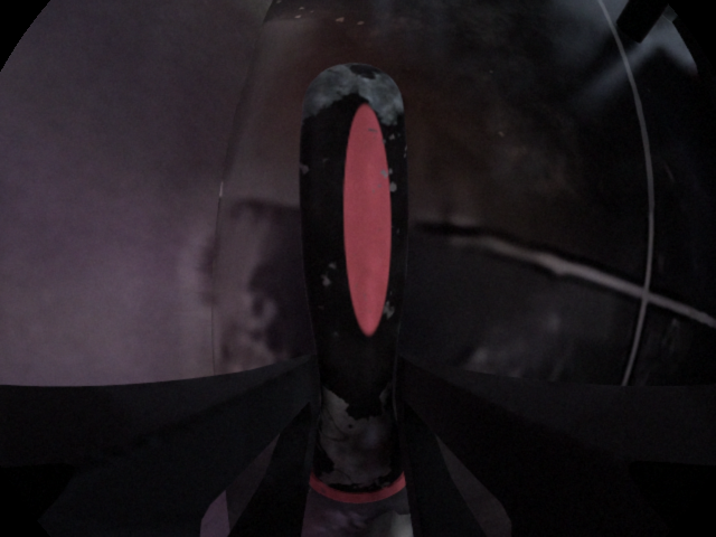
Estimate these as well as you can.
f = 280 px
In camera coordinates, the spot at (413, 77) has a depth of 124 mm.
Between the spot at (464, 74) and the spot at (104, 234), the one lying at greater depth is the spot at (464, 74).
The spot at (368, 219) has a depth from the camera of 60 mm.
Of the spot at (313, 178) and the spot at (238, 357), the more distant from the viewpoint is the spot at (238, 357).
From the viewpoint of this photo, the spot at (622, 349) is 104 mm away.
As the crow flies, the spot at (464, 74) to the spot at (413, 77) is 30 mm.
